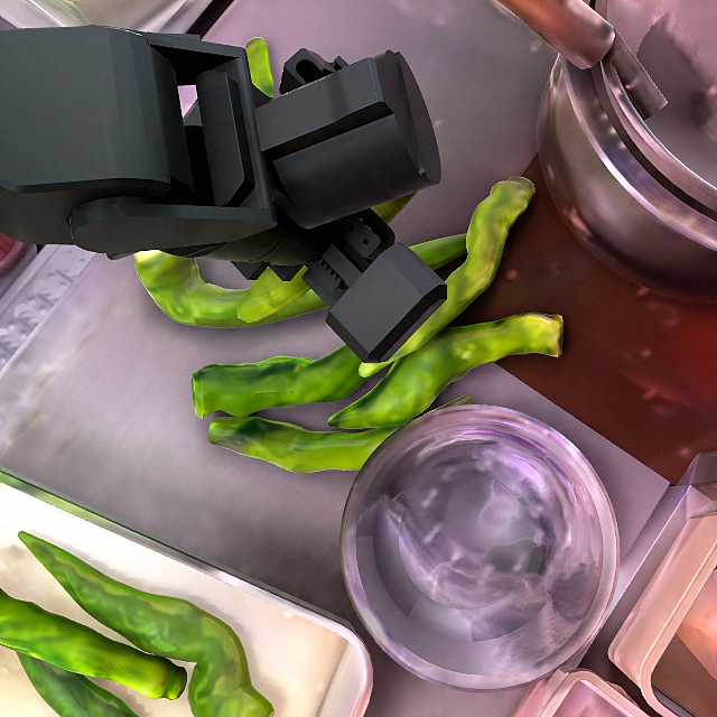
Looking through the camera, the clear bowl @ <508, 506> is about 23.2 inches away.
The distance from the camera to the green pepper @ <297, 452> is 22.3 inches.
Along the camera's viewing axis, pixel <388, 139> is 11.5 inches out.
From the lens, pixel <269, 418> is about 23.9 inches away.
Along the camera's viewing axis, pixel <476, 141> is 25.7 inches out.
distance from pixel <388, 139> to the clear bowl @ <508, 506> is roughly 14.7 inches
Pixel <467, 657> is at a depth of 20.8 inches.
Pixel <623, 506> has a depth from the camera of 23.5 inches.
